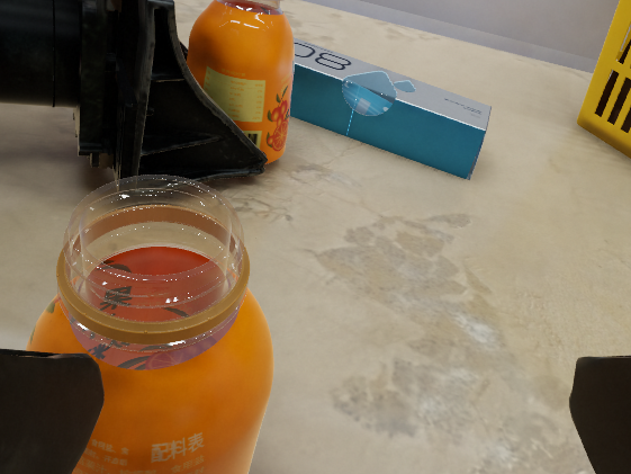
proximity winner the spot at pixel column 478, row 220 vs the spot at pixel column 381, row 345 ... the spot at pixel column 381, row 345
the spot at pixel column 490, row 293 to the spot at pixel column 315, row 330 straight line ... 0.11m
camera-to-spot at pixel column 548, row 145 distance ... 0.45m
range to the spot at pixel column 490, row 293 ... 0.29m
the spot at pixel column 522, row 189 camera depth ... 0.38m
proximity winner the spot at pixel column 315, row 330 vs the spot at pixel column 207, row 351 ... the spot at pixel column 207, row 351
